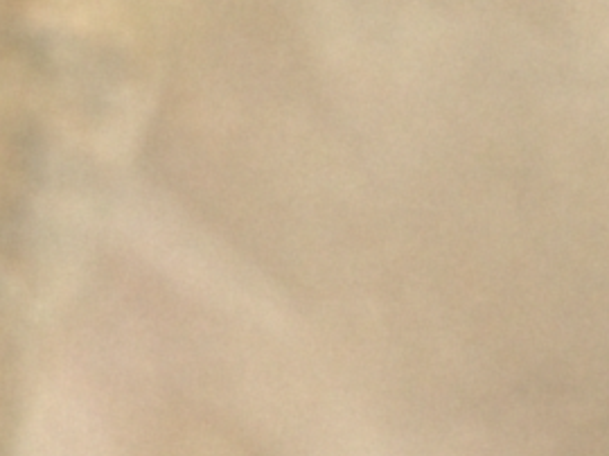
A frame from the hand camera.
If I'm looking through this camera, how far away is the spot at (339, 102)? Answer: Approximately 17.2 centimeters.
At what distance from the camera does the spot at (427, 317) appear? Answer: Roughly 17.3 centimeters.
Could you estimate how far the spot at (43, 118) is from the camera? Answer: 17.2 centimeters.
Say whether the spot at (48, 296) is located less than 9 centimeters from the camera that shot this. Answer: no
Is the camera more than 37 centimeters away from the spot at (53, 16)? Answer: no
